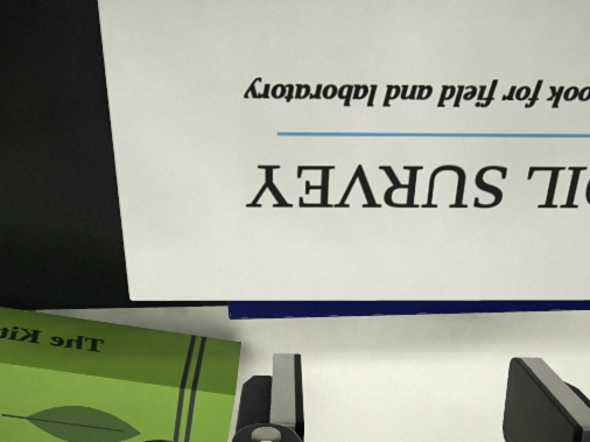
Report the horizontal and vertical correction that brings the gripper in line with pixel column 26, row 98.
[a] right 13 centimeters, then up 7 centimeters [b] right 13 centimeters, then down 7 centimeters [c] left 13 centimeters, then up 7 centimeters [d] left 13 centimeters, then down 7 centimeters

c

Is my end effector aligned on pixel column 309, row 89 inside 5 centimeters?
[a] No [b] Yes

a

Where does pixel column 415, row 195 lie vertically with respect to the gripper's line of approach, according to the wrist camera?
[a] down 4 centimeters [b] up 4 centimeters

b

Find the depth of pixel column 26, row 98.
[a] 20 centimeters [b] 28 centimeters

b

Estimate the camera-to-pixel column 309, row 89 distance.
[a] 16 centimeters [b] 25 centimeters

a

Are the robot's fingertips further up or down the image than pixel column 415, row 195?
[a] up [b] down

b

